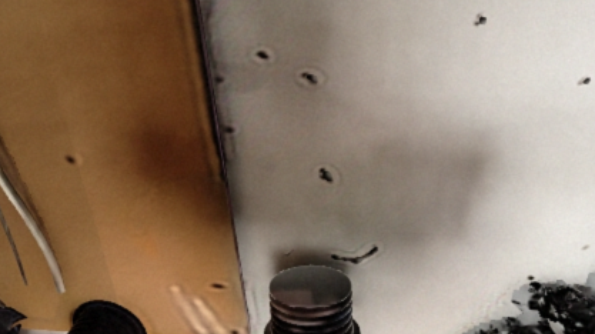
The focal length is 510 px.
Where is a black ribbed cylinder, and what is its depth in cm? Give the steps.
Position in the image: (320, 333)
Edges: (271, 314), (352, 314)
Size in the image = 352 - 271 = 81 px
Physical size ≈ 3.0 cm
Depth = focal length × physical size / size in the image = 510 × 3.0 / 81 = 18.9 cm
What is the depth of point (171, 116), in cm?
18.2
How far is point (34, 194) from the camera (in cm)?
21.4
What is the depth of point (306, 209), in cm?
19.8
